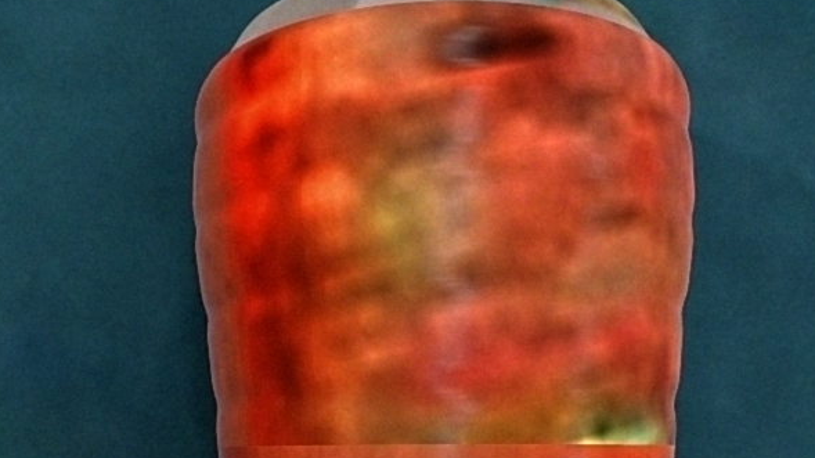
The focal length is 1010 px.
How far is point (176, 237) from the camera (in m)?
0.161
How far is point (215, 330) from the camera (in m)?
0.123
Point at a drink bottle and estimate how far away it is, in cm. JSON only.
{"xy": [501, 372], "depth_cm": 10.4}
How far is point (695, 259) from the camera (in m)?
0.183
